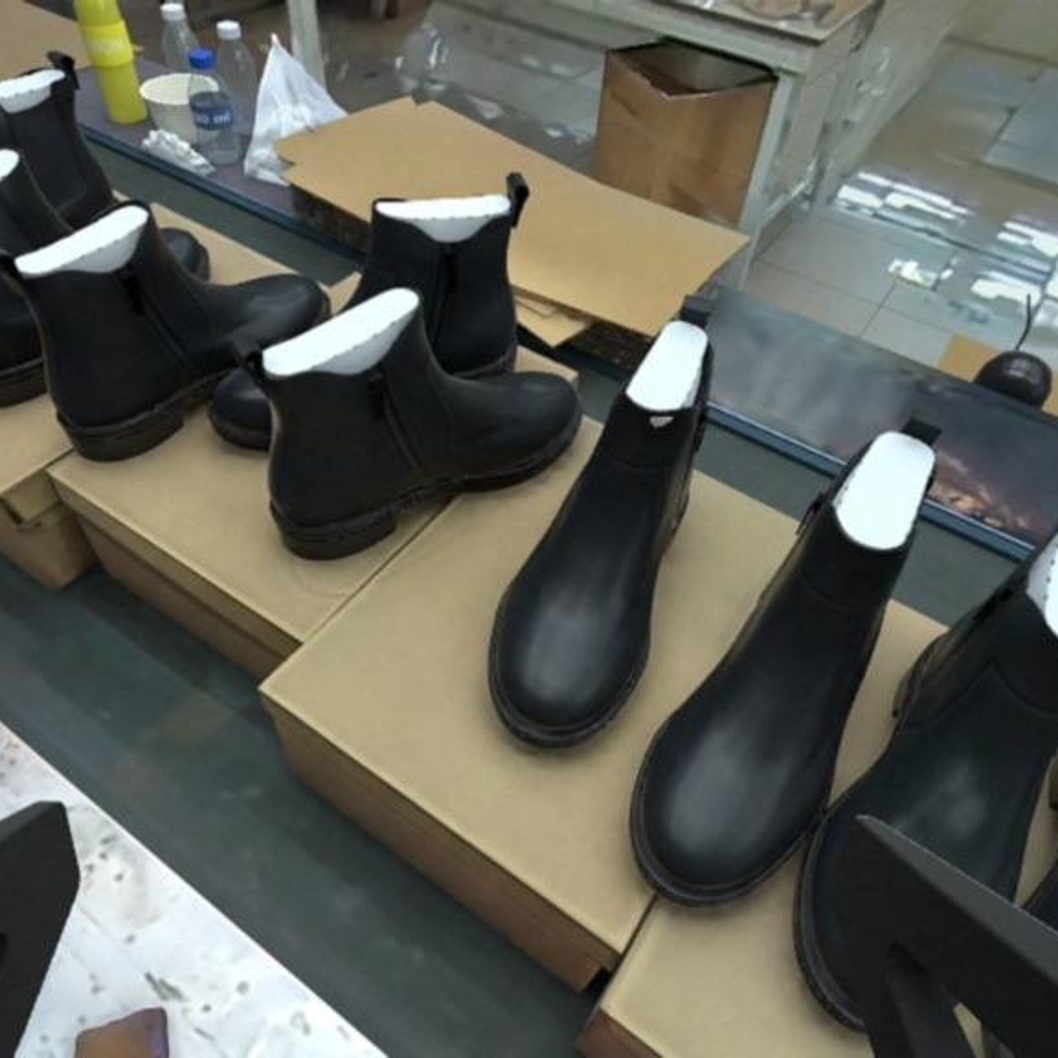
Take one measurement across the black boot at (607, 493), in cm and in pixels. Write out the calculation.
Real size ≈ 25.1 cm
Endpoints: (542, 749), (646, 345)
Size in pixels = √((646 - 542)² + (749 - 345)²) = 417 px
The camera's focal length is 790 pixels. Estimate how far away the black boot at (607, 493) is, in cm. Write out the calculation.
Depth = focal length × real size / size in pixels = 790 × 25.1 / 417 = 47.6 cm
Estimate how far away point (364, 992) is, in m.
0.49
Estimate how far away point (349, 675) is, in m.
0.49
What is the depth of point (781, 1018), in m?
0.38
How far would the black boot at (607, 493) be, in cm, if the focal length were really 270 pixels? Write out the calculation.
Depth = focal length × real size / size in pixels = 270 × 25.1 / 417 = 16.3 cm
